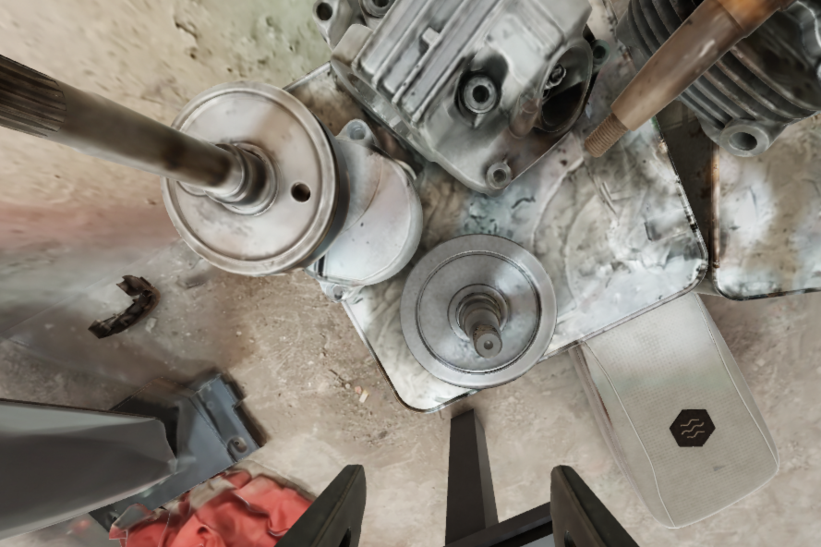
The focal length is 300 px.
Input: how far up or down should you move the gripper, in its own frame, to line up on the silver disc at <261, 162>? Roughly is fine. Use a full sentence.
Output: The gripper's vertical error to the silver disc at <261, 162>, expressed in its own frame, is 9 centimeters up.
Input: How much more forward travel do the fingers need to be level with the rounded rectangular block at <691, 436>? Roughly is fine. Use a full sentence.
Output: The fingertips would draw level with the rounded rectangular block at <691, 436> after a forward move of 22 centimeters.
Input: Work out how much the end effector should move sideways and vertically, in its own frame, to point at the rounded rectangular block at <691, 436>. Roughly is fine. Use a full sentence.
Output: In the gripper frame, pointing the fingers straight at the rounded rectangular block at <691, 436> calls for a shift of 30 centimeters to the right and 23 centimeters down.
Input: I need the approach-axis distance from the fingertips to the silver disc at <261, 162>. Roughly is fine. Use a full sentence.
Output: The approach depth from the fingertips to the silver disc at <261, 162> is about 11 centimeters.
